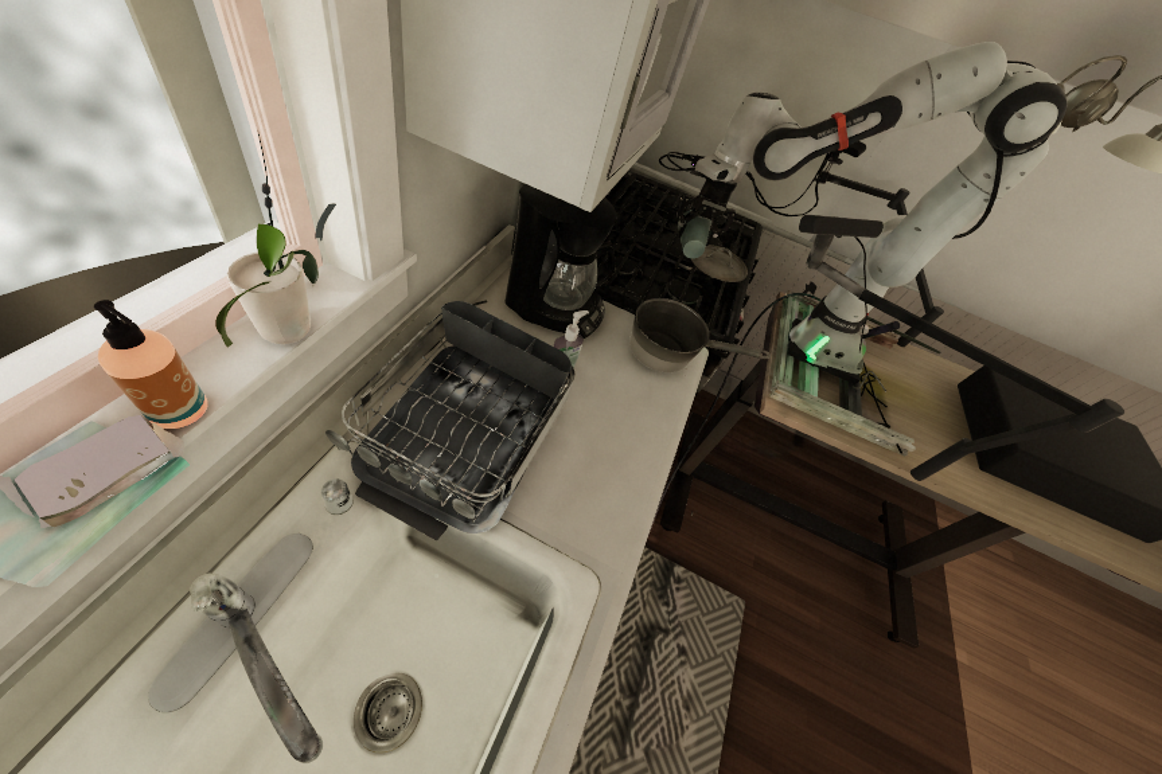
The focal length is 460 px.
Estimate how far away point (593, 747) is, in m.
1.39
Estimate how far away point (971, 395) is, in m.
1.39
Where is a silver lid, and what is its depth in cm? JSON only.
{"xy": [730, 264], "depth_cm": 145.4}
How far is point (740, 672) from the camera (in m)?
1.61
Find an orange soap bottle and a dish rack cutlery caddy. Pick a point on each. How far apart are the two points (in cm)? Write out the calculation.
Orange soap bottle: pixel (127, 344), depth: about 46.8 cm
Dish rack cutlery caddy: pixel (548, 360), depth: about 96.6 cm
Difference across the image: about 42.6 cm
Depth difference = 96.6 - 46.8 = 49.8 cm
Straight-line distance = sqrt(difference across the image^2 + depth difference^2) = sqrt(42.6^2 + 49.8^2) = 65.5 cm
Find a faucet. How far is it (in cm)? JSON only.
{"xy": [256, 595], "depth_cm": 67.3}
